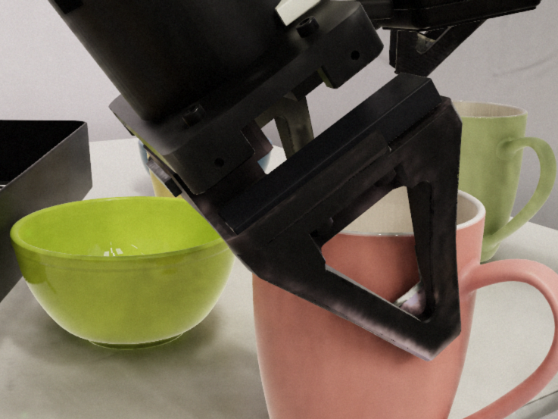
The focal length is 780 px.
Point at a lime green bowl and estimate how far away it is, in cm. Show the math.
Pixel: (99, 286)
Edge pixels: (26, 283), (234, 262)
Span in pixels = sqrt((234 - 26)**2 + (283 - 262)**2) = 209 px
True span ~ 9.7 cm
Distance from the camera = focal length * true span / span in pixels = 780 * 9.7 / 209 = 36.2 cm
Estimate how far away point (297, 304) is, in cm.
25.3
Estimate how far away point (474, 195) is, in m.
0.505
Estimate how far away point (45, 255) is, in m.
0.347
